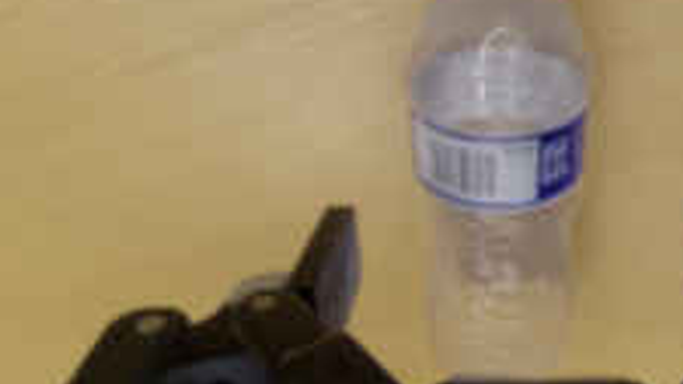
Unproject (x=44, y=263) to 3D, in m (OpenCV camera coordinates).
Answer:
(-0.137, 0.031, 0.381)

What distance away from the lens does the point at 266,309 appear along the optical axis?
0.134 m

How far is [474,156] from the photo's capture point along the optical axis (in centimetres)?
21.8

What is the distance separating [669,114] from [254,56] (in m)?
0.174

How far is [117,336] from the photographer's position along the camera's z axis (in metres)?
0.133

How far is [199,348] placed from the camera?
0.136 metres

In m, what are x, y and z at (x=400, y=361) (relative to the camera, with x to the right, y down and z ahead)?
(0.036, 0.090, 0.385)

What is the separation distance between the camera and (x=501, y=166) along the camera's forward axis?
217 millimetres

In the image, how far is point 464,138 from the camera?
0.707 feet

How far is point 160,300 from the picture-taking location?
0.384m

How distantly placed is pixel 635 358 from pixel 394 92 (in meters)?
0.203

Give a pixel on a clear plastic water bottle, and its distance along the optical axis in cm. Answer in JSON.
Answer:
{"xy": [519, 32], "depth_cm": 19.7}

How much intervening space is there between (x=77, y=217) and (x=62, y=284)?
0.047m

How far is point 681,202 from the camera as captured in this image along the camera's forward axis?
0.945 feet
